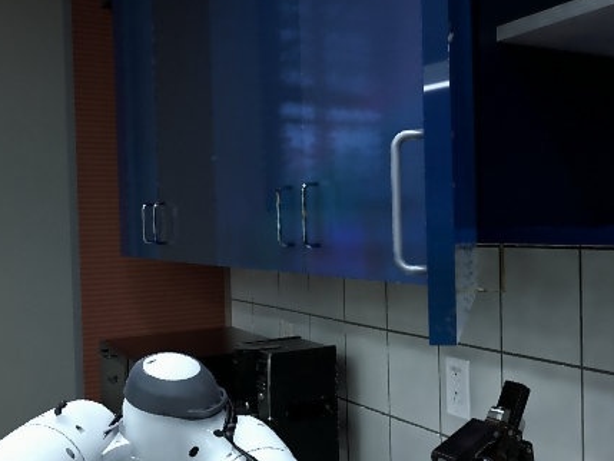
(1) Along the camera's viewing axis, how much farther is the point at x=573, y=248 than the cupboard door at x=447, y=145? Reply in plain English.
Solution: My estimate is 759 millimetres.
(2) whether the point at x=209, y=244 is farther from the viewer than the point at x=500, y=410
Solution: yep
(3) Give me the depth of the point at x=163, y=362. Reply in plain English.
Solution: 951 millimetres or so.
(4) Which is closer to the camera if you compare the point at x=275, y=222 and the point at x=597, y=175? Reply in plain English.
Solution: Looks like the point at x=597, y=175.
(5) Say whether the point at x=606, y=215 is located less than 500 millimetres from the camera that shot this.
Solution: nope
